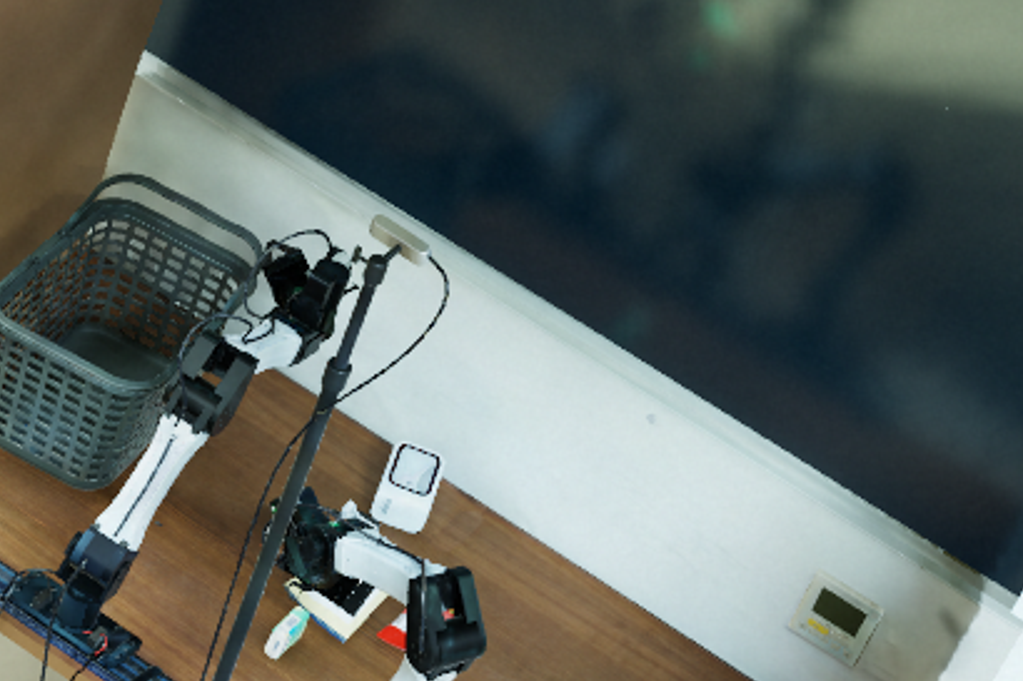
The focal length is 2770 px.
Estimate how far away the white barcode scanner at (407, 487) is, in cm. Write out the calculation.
True size ≈ 13.8 cm
Endpoints: (394, 525), (423, 446)
Size in pixels = √((423 - 394)² + (525 - 446)²) = 84 px
Depth = focal length · true size / size in pixels = 2770 · 13.8 / 84 = 455.1 cm
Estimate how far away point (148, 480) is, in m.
3.94
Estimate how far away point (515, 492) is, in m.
4.54
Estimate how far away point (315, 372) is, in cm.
464.4
